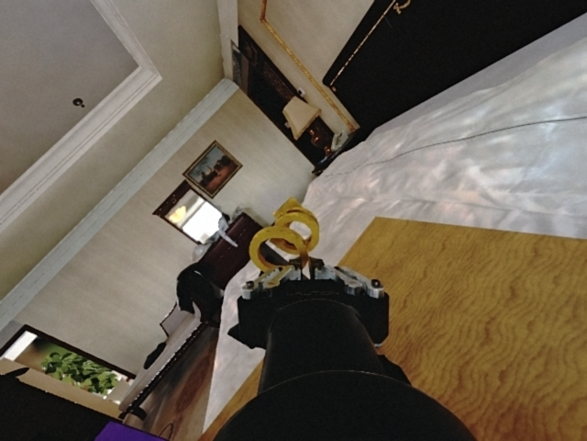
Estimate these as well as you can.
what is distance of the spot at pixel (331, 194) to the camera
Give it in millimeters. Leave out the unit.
1171
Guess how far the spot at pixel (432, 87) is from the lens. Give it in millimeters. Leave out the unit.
1265
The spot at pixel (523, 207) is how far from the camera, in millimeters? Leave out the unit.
352
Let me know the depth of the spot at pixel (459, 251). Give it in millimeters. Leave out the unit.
319
